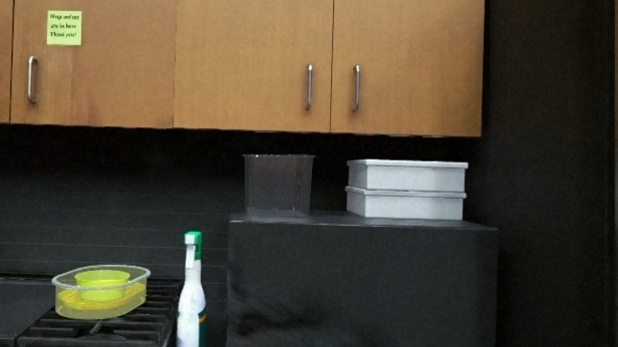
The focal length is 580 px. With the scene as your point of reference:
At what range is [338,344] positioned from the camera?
1.176 meters

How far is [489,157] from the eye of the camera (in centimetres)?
138.4

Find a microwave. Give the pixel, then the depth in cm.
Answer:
(410, 295), 119.4 cm

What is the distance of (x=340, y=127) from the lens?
4.346ft

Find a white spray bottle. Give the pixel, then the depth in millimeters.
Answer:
[196,340], 1171 millimeters

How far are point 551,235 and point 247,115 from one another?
0.650m

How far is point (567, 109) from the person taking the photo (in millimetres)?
1062

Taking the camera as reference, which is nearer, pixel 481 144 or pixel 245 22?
pixel 245 22

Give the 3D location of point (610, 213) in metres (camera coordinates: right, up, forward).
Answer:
(0.459, -0.060, 0.958)

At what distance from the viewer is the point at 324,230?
1.170 meters

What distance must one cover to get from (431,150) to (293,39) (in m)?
0.566

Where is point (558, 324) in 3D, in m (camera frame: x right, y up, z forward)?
(0.436, -0.267, 1.093)

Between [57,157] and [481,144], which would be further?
[57,157]

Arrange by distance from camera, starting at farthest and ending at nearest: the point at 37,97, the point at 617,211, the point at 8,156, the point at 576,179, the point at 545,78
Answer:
the point at 8,156 → the point at 37,97 → the point at 545,78 → the point at 576,179 → the point at 617,211

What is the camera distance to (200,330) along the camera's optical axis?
1183mm

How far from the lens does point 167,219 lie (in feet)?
5.141

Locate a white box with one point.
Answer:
(383, 179)

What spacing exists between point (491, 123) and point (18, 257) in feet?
4.153

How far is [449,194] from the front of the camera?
1361mm

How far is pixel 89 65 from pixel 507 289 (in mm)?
1032
